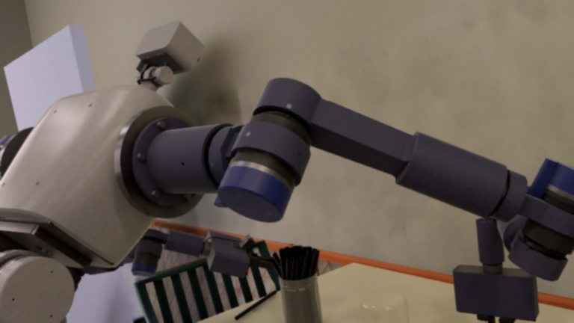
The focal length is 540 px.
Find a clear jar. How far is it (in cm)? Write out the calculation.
Position in the image: (304, 293)
Opposite edges: (281, 301), (319, 297)
Size in the image = √((319 - 281)² + (301 - 297)²) = 38 px
Actual size ≈ 9.3 cm
Depth = focal length · actual size / size in the image = 540 · 9.3 / 38 = 132.2 cm
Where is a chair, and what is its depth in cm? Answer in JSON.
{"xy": [143, 298], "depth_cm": 172.7}
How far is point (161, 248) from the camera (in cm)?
122.6
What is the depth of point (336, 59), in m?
1.799
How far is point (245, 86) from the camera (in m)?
2.248
